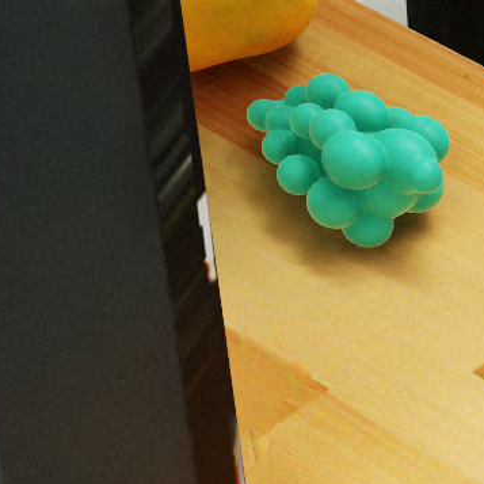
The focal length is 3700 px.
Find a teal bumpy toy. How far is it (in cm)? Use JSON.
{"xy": [372, 155], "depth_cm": 102.2}
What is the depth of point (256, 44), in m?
1.093
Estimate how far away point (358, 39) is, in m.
1.126
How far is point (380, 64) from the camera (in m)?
1.116
